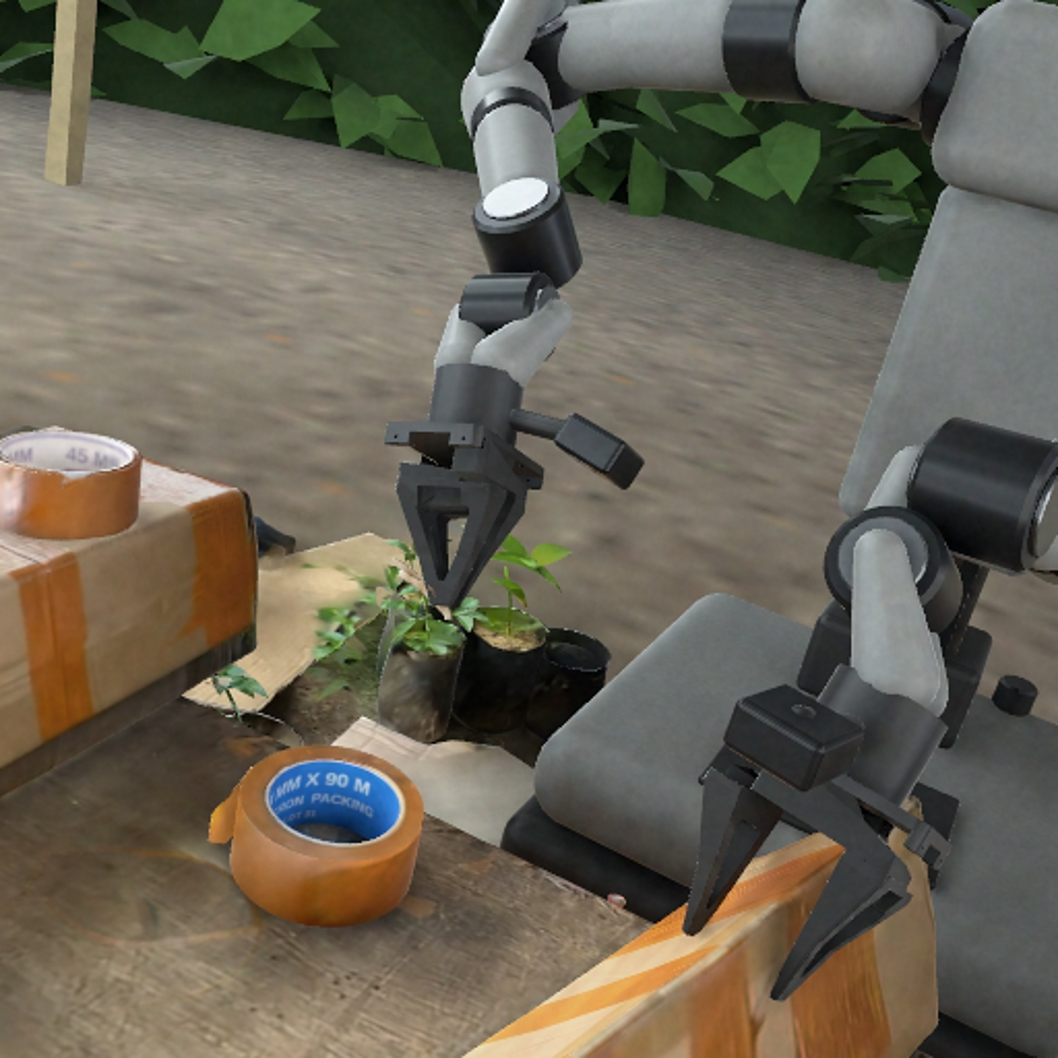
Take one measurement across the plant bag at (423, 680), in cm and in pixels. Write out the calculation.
True span: about 8.0 cm
Opposite edges: (382, 672), (454, 686)
Span in the image = sqrt((454 - 382)^2 + (686 - 672)^2) = 73 px
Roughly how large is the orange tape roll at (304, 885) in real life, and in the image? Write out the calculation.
True span: about 11.5 cm
Opposite edges: (213, 813), (417, 854)
Span in the image = sqrt((417 - 213)^2 + (854 - 813)^2) = 208 px
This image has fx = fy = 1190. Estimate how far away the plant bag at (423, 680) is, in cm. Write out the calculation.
Distance from the camera = focal length * true span / span in the image = 1190 * 8.0 / 73 = 130.4 cm
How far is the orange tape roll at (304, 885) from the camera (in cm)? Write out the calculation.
Distance from the camera = focal length * true span / span in the image = 1190 * 11.5 / 208 = 65.8 cm
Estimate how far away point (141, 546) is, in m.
0.751
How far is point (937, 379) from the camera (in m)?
0.946
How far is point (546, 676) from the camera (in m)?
1.364
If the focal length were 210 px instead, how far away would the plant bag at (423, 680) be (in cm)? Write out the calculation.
Distance from the camera = focal length * true span / span in the image = 210 * 8.0 / 73 = 23.0 cm
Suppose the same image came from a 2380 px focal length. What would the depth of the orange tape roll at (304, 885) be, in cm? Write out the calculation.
Distance from the camera = focal length * true span / span in the image = 2380 * 11.5 / 208 = 131.6 cm
